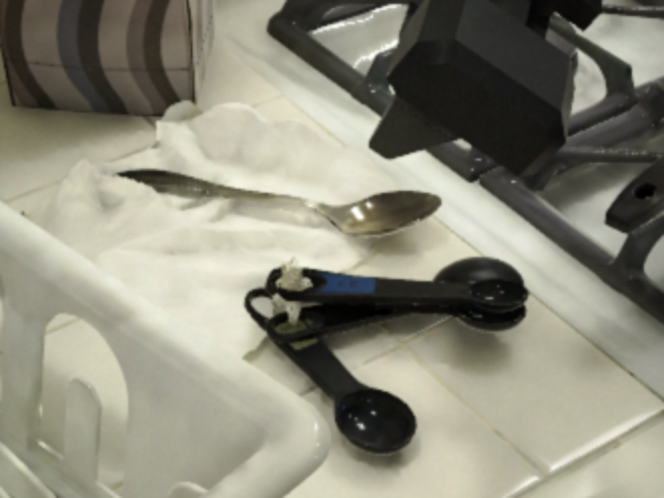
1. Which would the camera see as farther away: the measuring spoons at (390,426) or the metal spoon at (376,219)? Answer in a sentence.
I'd go with the metal spoon.
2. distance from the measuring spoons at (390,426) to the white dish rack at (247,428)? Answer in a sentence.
That's roughly 0.152 m.
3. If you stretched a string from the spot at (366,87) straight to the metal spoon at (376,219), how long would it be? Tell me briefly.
~0.144 m
